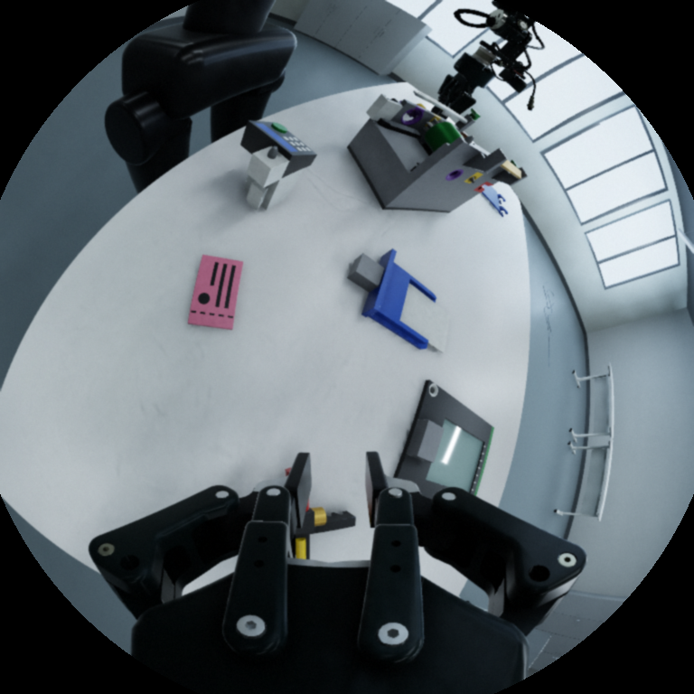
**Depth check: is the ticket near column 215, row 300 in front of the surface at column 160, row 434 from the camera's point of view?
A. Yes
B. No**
B.

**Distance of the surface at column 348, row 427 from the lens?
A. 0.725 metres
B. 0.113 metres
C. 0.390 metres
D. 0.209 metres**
D.

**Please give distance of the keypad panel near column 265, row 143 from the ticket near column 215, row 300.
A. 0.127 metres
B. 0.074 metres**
A.

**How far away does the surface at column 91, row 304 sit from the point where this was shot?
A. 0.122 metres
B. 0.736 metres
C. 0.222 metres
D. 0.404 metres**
A.

